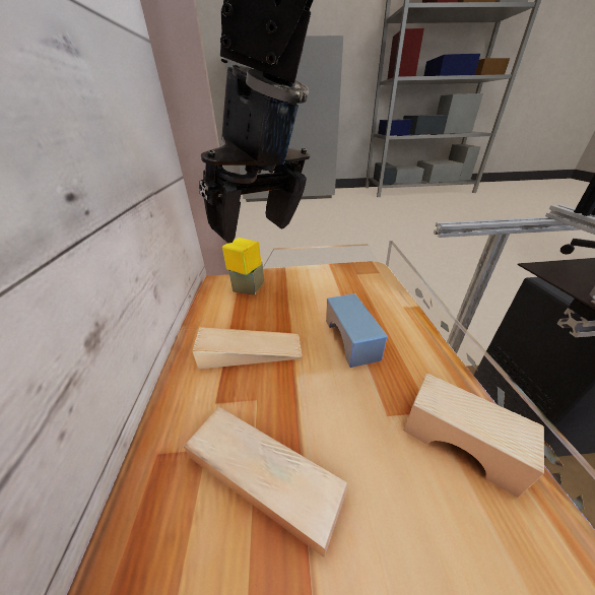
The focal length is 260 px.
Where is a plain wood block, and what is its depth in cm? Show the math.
Position in the image: (219, 449)
Endpoints: (204, 423), (336, 520)
Size in pixels = sqrt((336 - 204)^2 + (520 - 423)^2) = 164 px
True size: about 8.9 cm
Depth = focal length * true size / size in pixels = 260 * 8.9 / 164 = 14.1 cm
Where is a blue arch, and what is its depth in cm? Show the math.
Position in the image: (359, 328)
Endpoints: (340, 296), (373, 362)
Size in pixels = sqrt((373 - 340)^2 + (362 - 296)^2) = 74 px
True size: about 6.5 cm
Depth = focal length * true size / size in pixels = 260 * 6.5 / 74 = 22.8 cm
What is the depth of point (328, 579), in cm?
11.9
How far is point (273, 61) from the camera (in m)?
0.145
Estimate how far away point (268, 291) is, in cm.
31.3
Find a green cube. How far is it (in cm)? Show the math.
Position in the image: (241, 281)
Endpoints: (231, 283), (263, 277)
Size in pixels = sqrt((263 - 231)^2 + (283 - 277)^2) = 33 px
True size: about 3.8 cm
Depth = focal length * true size / size in pixels = 260 * 3.8 / 33 = 29.9 cm
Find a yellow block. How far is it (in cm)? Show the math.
Position in the image: (241, 255)
Endpoints: (224, 258), (259, 254)
Size in pixels = sqrt((259 - 224)^2 + (258 - 254)^2) = 35 px
True size: about 3.8 cm
Depth = focal length * true size / size in pixels = 260 * 3.8 / 35 = 28.2 cm
